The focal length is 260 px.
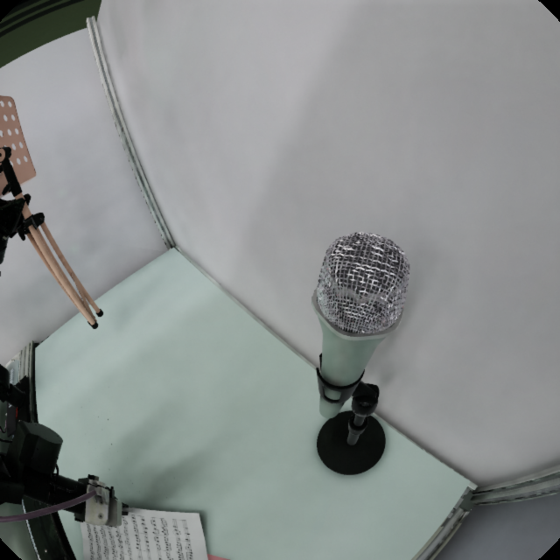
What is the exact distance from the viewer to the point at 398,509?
0.27 meters

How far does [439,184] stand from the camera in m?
0.14

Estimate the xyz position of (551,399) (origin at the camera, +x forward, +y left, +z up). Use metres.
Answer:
(0.126, -0.244, -0.107)

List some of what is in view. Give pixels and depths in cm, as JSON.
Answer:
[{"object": "pink folding music stand", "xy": [52, 265], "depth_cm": 42.7}, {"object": "black microphone stand", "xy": [345, 432], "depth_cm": 37.8}]

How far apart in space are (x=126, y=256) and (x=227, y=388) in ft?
2.29

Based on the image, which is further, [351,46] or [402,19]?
[351,46]

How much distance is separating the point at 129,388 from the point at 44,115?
0.87m

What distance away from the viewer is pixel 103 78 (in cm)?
51.8

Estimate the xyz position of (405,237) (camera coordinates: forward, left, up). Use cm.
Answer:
(19.4, -10.1, 3.4)

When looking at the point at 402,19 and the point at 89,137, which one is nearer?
the point at 402,19

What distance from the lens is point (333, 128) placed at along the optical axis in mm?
182

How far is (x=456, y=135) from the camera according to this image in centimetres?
11.5

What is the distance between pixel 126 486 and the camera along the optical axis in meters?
0.34

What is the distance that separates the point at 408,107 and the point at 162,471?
24.16 inches

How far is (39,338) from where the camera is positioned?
2.369 feet

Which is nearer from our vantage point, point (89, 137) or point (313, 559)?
point (313, 559)

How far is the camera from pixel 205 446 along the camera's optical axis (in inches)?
16.05

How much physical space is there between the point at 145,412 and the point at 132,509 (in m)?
0.22
